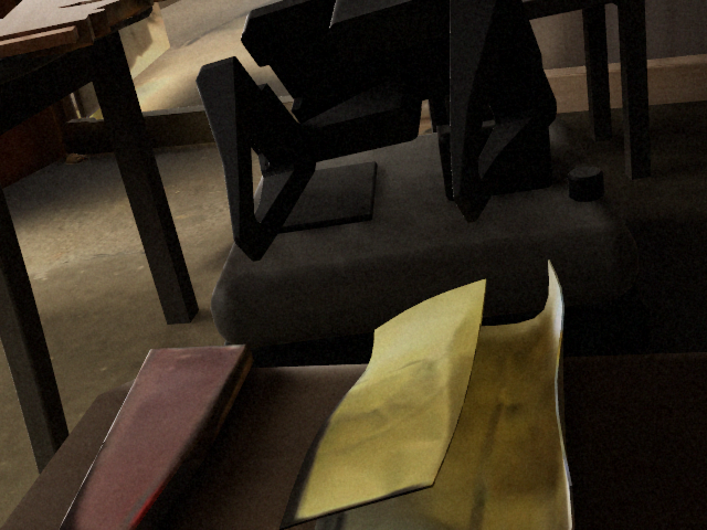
Q: closer one? the small pink sanding block located at (193, 398) / the surface at (51, 346)
A: small pink sanding block located at (193, 398)
Q: I'm trying to figure out how much farther back the surface at (674, 179) is than the surface at (667, 357). Any idea, in m? Just the number.
A: 1.24
Q: Say the depth of the surface at (693, 234). Give it in m. Just the number.
A: 1.31
Q: Between the surface at (378, 200) and the surface at (62, 265), which is at greater depth?
A: surface at (62, 265)
Q: depth from camera for the surface at (579, 449)
Give it in m. Just the number.
A: 0.24
Q: dist the small pink sanding block located at (193, 398) to the surface at (51, 346), in m? Just the number.
A: 1.16
Q: Report the point-to-point distance between the surface at (378, 200) and the surface at (667, 357). Give it in m. Just the number.
A: 0.86
